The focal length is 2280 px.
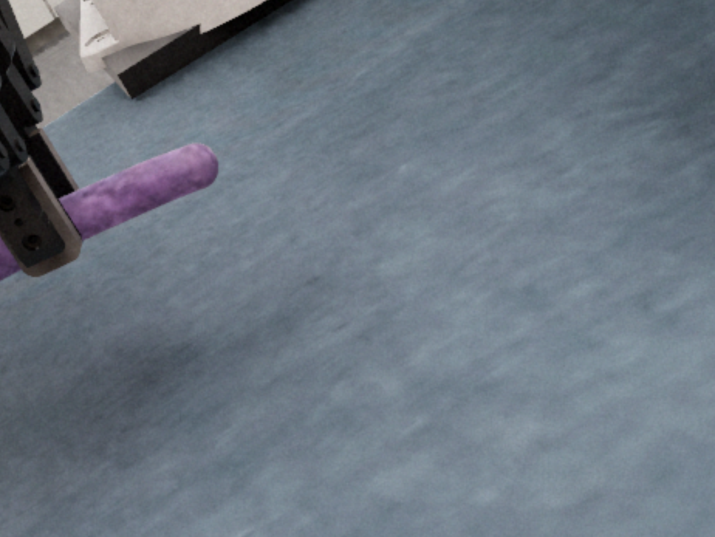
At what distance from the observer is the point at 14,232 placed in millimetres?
739

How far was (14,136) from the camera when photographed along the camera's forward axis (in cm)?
73.1

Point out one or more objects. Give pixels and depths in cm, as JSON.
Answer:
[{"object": "purple wavy stick", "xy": [109, 197], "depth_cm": 74.9}]

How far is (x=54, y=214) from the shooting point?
2.438ft

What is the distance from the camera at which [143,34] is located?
1.140 m

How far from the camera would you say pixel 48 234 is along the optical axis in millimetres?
739

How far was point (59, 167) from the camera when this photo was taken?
762 mm

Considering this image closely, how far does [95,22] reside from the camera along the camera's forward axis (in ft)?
3.969
